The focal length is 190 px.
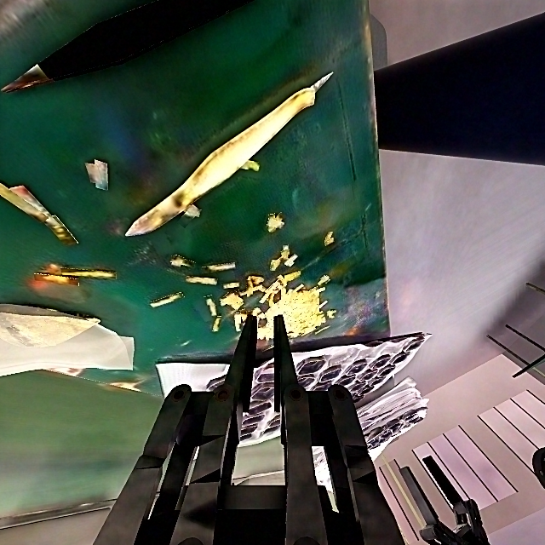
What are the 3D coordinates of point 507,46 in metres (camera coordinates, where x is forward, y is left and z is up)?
(0.264, -0.333, 0.320)

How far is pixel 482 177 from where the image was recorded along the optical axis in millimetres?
1238

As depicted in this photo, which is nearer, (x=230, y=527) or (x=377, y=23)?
(x=230, y=527)

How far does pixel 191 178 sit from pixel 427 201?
1.580 meters

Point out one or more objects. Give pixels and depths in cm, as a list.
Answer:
- black tweezers (114,42): 7.8 cm

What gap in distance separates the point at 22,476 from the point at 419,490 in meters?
0.637

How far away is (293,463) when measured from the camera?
0.061 m

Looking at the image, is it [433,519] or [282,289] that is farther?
[433,519]

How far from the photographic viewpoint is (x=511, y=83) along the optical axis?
0.258 m

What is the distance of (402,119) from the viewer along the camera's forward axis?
406mm

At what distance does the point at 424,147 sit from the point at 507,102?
0.146 meters

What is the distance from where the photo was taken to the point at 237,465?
0.655 meters

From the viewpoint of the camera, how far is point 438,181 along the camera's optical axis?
114.3cm

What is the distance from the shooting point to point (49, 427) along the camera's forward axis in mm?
224

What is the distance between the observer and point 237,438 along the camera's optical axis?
8.6 centimetres

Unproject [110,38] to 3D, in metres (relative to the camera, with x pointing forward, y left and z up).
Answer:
(0.077, 0.067, 0.097)

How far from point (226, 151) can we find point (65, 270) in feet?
0.442

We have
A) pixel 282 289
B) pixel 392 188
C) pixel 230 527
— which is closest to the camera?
pixel 230 527
